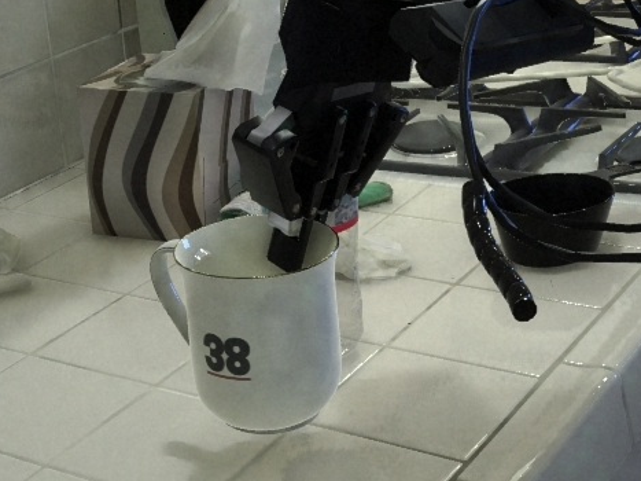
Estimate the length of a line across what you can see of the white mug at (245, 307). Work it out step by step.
Physical span ≈ 12.3 cm
Opposite edges: (243, 215), (248, 432)
Span in pixels = √((248 − 243)² + (432 − 215)²) = 217 px
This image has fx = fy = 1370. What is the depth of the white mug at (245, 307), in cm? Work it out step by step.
Distance = focal length × physical span / span in pixels = 1370 × 12.3 / 217 = 77.7 cm
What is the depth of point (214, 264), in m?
0.778
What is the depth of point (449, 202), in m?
1.171
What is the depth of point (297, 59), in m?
0.703
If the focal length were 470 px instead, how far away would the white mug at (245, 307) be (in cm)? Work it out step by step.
Distance = focal length × physical span / span in pixels = 470 × 12.3 / 217 = 26.6 cm
